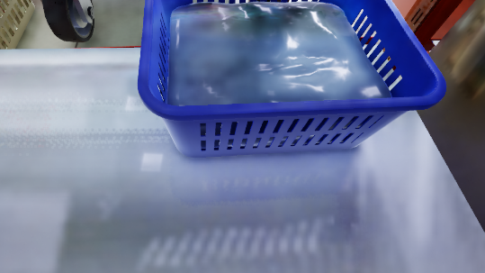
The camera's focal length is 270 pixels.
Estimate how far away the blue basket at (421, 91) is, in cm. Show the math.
Physical size: about 30.4 cm
Opposite edges: (139, 61), (429, 55)
Size in pixels = sqrt((429 - 139)^2 + (61 - 55)^2) = 290 px
Distance from the camera = focal length * physical size / size in pixels = 270 * 30.4 / 290 = 28.3 cm
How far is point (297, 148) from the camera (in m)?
0.344
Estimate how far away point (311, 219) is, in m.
0.311
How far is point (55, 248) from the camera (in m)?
0.283
